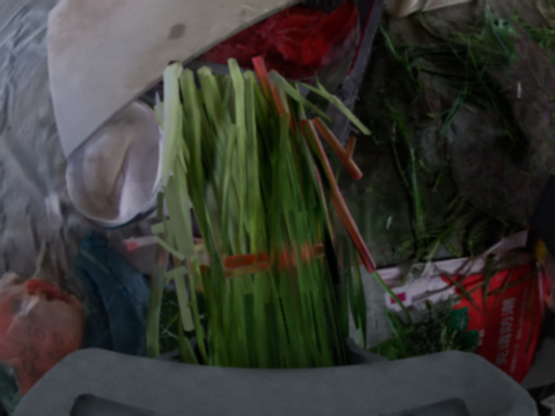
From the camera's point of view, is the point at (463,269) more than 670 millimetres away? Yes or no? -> no
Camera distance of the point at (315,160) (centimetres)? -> 13.6 centimetres
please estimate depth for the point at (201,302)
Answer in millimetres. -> 565 millimetres
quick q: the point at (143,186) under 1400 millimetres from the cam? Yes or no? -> yes
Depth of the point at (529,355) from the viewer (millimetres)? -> 417 millimetres
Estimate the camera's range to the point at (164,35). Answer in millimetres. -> 307 millimetres
